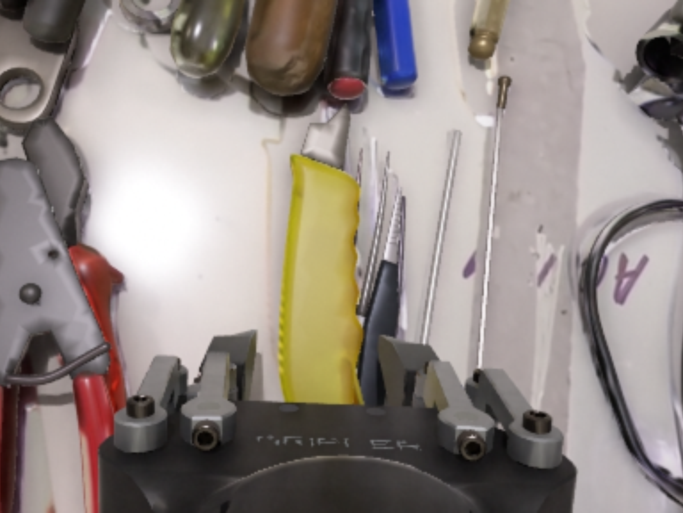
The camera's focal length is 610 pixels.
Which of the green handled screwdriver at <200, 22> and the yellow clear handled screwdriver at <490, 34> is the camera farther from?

The yellow clear handled screwdriver is further away.

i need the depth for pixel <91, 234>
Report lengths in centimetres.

Close to 24.7 cm.

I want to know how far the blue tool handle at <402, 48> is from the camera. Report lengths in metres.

Its depth is about 0.274 m.

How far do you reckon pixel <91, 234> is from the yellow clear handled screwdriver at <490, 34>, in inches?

It's about 7.9 in.

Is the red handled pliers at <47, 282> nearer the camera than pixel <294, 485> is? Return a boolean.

false

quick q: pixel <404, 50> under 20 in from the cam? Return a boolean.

true

